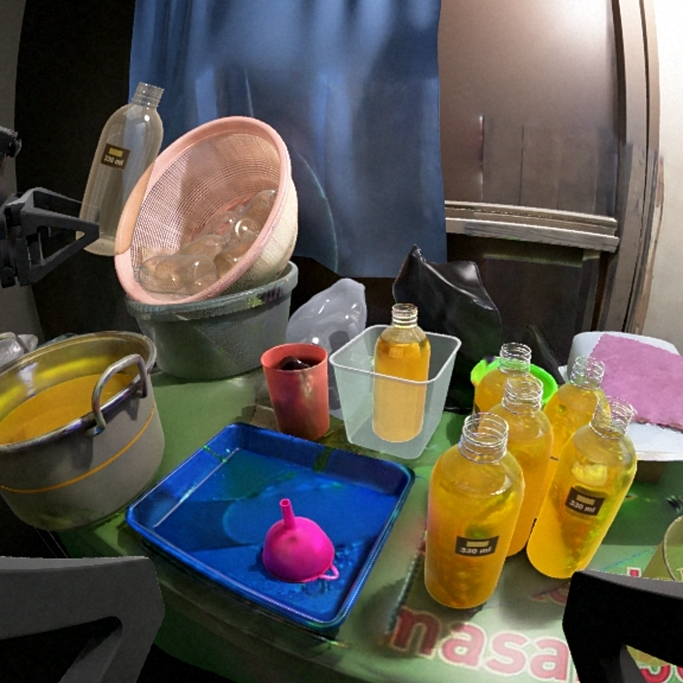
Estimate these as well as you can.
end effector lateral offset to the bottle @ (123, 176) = left: 9.0 in
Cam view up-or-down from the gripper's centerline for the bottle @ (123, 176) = up
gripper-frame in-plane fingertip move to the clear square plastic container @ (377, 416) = left: 0.3 in; down: 0.9 in
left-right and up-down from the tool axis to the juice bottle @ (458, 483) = right: 1.8 in; down: 1.2 in
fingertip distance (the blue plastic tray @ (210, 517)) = 13.9 in
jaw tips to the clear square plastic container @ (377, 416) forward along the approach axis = 14.1 in
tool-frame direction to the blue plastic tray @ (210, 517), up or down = down
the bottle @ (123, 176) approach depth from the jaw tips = 8.1 in
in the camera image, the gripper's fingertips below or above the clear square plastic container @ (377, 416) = below
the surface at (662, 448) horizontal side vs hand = right
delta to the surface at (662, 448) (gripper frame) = right: 10.3 in; down: 1.8 in; forward: 9.5 in
